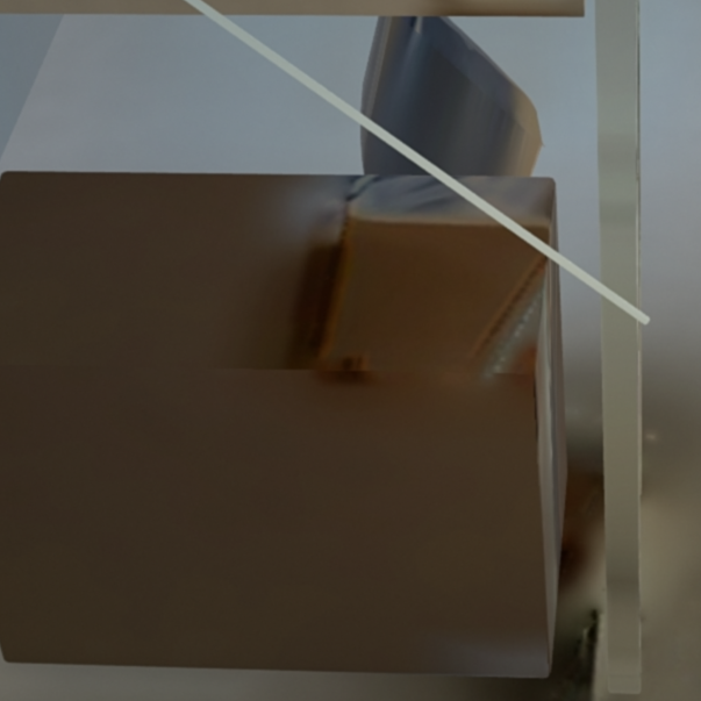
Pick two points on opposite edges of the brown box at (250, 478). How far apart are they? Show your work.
Actual size ≈ 30.2 cm
Edge pixels: (247, 669), (256, 173)
Apparent size = sqrt((256 - 247)^2 + (669 - 173)^2) = 496 px
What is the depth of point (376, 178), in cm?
132.2
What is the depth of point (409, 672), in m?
1.340
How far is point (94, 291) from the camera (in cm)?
124.8
